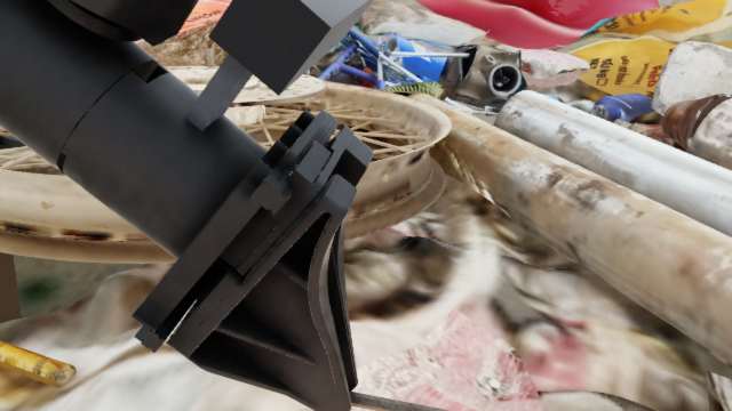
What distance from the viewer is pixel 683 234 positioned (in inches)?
17.57

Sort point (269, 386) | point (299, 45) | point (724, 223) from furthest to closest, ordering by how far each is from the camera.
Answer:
point (724, 223), point (269, 386), point (299, 45)

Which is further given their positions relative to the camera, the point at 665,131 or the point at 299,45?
the point at 665,131

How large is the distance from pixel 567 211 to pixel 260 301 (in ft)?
1.163

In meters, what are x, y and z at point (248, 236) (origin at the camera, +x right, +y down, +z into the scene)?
(-0.042, 0.011, 0.208)

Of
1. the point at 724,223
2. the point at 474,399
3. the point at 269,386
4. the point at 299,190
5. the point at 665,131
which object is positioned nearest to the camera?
the point at 299,190

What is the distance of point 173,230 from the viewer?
21.3 centimetres

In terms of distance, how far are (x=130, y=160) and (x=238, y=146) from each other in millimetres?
38

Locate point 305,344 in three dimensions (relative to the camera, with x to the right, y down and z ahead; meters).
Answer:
(-0.025, 0.059, 0.246)

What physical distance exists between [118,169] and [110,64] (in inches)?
1.48

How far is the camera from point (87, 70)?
202mm

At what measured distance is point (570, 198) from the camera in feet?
1.694

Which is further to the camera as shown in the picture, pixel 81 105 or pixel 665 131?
pixel 665 131

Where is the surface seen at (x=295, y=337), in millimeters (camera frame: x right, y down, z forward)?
(-30, 56, 244)

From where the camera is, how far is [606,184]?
51.6 cm

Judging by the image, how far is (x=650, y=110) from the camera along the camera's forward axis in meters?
1.015

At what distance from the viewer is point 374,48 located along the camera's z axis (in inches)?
39.47

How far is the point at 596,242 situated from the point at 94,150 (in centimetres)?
40.7

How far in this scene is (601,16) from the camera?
1.509m

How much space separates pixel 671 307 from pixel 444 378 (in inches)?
7.74

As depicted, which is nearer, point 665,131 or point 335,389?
point 335,389

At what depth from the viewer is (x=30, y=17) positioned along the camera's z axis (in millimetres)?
198

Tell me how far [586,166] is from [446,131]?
203 mm
